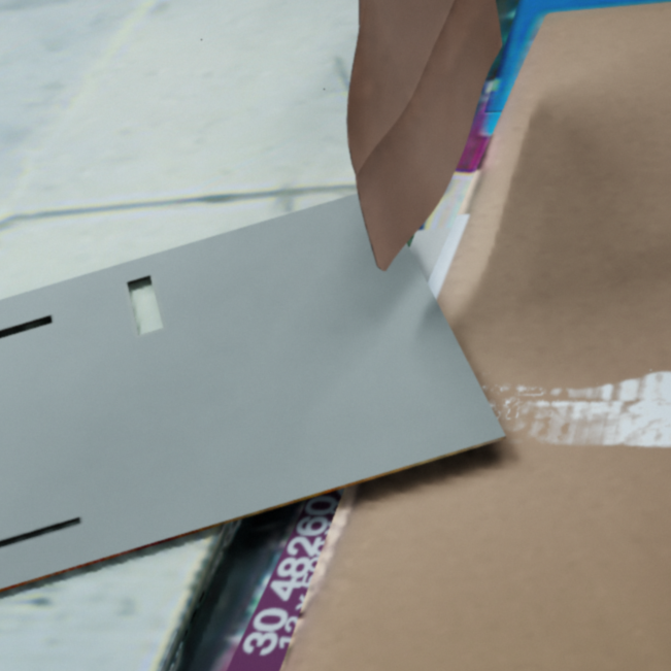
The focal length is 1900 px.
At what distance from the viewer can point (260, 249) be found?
76.4 centimetres

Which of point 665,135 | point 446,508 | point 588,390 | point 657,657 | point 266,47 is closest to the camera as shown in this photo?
point 657,657

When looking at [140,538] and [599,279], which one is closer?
[140,538]

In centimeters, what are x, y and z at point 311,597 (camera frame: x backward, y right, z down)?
(-58.8, -0.7, 8.1)

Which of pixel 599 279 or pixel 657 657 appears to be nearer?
pixel 657 657

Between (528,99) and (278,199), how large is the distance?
12.7cm

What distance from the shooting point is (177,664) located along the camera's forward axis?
0.581 metres

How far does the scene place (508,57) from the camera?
895 mm

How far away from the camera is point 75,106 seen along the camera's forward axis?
93.5 centimetres

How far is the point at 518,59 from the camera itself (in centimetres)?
89.1

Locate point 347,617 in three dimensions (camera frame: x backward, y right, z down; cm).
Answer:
(-57.7, 0.4, 8.6)

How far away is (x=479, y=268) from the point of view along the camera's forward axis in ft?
2.407

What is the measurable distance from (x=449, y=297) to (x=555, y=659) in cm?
20.8

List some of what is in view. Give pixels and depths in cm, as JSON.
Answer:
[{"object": "brown strip", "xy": [415, 72], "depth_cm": 71.3}, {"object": "grey plate", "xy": [229, 379], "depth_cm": 68.8}]

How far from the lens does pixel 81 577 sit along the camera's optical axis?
615mm

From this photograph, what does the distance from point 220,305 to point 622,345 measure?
160mm

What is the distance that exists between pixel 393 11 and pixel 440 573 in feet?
0.740

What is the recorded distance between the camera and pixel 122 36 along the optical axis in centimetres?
100.0
